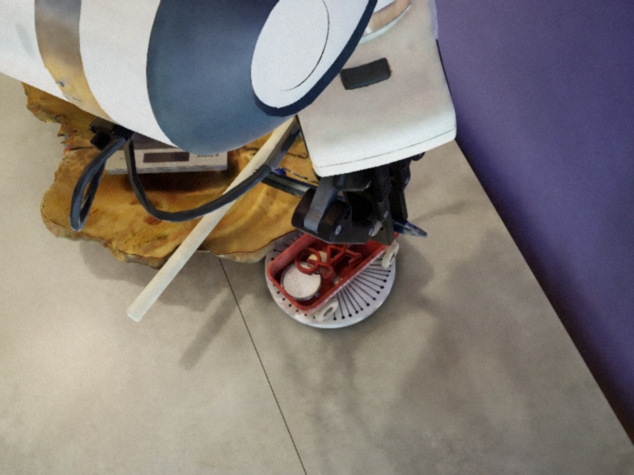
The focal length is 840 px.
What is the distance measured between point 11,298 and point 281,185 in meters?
0.254

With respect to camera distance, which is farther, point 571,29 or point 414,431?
point 414,431

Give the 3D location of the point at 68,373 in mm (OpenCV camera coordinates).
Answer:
(-192, 105, 648)

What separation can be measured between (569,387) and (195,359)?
28.2 centimetres

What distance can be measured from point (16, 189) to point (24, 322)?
12.5cm

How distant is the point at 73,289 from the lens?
679 mm

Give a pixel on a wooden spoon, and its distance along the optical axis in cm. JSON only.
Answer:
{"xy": [210, 221], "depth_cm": 62.8}

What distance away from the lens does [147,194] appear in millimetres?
685

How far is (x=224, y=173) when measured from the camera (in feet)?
2.275

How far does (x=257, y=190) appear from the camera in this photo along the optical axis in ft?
2.224

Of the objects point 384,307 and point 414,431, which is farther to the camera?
point 384,307

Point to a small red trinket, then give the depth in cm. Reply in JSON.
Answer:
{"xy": [316, 263], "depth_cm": 63.0}

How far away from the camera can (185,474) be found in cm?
60.9

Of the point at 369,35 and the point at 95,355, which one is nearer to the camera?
the point at 369,35

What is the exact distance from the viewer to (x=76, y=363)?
2.136ft

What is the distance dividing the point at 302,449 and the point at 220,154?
0.240 metres

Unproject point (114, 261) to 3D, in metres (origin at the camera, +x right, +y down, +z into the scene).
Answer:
(-0.166, 0.020, 0.687)

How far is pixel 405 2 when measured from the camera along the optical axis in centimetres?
35.2

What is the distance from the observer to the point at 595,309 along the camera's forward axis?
61.1 centimetres
